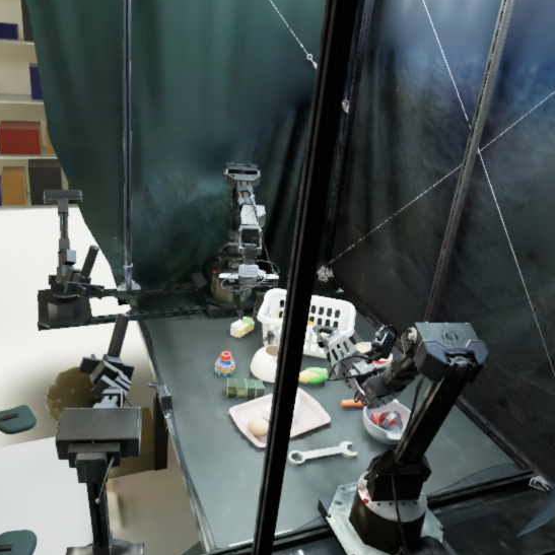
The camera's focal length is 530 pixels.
the camera and the toy wrench at (313, 456) more than 200 centimeters apart? True or false?
Answer:
False.
Point (99, 185) is how far from the camera? Report lengths in centimeters.
Answer:
164 centimeters.
Point (348, 51) or the white basket at (348, 321), which one's closer?
Answer:
Point (348, 51).
